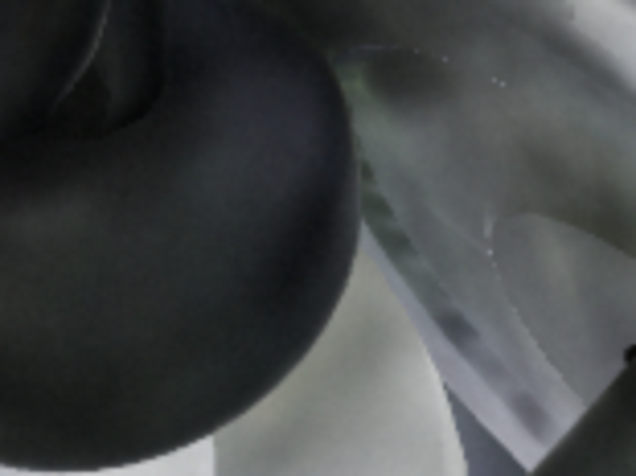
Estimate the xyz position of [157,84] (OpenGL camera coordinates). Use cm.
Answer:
(-1.7, 1.7, -45.5)

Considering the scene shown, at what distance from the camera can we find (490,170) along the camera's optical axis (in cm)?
47.0

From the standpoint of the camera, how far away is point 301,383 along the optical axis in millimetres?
490

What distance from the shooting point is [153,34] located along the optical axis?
0.453 m

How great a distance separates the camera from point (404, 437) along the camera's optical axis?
483 millimetres

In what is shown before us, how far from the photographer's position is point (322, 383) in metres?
0.489

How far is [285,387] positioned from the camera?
0.490 meters

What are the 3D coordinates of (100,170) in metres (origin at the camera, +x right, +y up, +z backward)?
(-0.023, 0.007, -0.452)

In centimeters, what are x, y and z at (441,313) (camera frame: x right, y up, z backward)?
(1.5, -0.9, -52.4)

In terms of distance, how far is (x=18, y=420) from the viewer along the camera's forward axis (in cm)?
45.9

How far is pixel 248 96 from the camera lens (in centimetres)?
45.9

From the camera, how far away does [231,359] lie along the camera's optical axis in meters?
0.458
